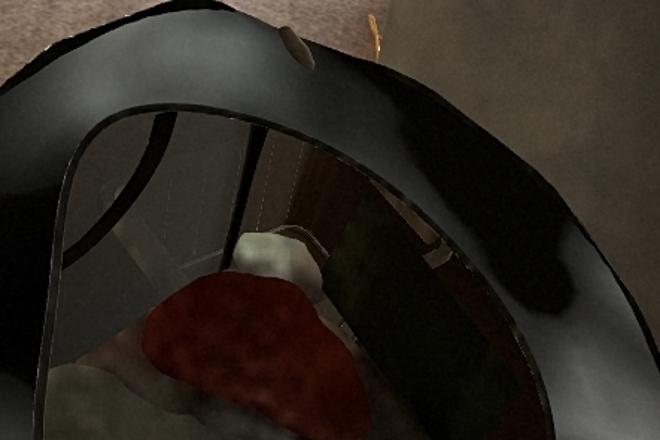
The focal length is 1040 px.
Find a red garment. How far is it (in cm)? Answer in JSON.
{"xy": [237, 342], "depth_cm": 58.3}
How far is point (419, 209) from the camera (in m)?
0.502
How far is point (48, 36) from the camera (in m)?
1.365
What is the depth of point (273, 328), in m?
0.585
